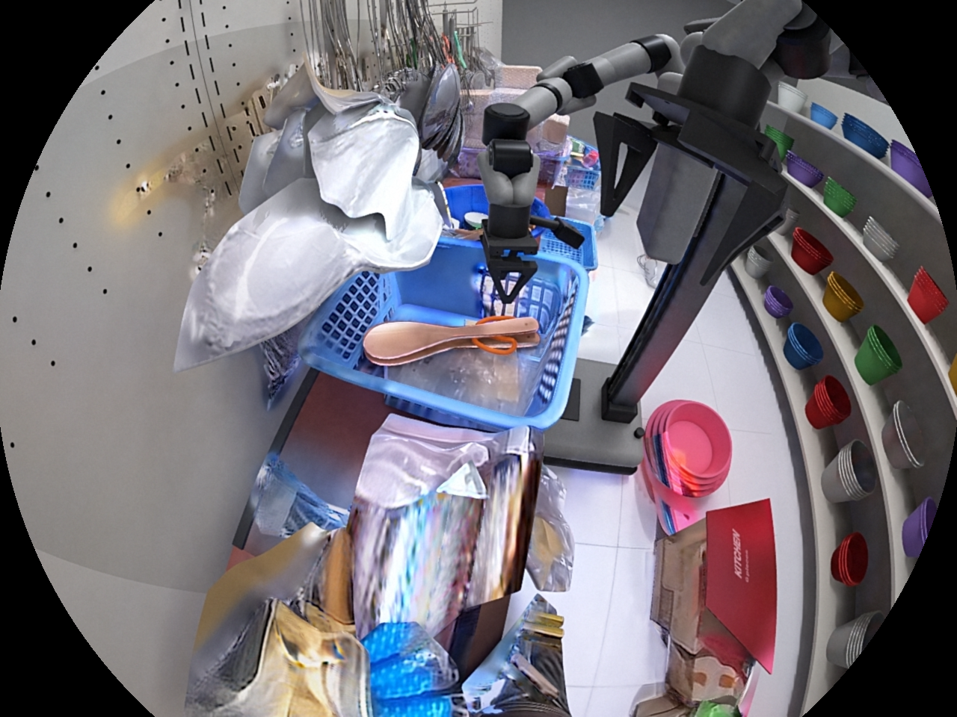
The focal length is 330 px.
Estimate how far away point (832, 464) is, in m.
0.933
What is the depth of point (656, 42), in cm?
40.0
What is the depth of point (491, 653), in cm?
50.6
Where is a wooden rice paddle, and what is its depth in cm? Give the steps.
Pixel: (402, 334)
Edge pixels: (363, 341), (539, 328)
Apparent span = √((539 − 363)² + (341 − 328)²) = 176 px
True span ≈ 31.9 cm
Depth = focal length × true span ÷ apparent span = 330 × 31.9 ÷ 176 = 59.8 cm
